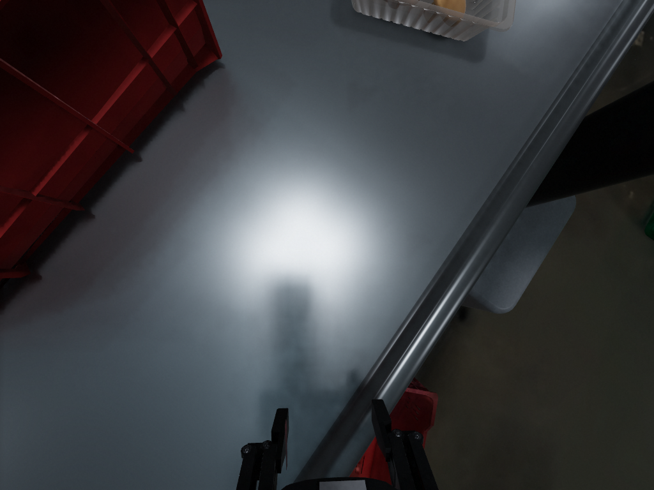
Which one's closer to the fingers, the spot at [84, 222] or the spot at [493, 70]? spot at [84, 222]
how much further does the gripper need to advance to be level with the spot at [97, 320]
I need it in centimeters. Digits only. 6.7
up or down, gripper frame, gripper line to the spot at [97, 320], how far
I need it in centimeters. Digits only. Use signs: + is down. -3.9
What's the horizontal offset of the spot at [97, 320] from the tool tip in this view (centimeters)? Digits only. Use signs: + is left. 19.4
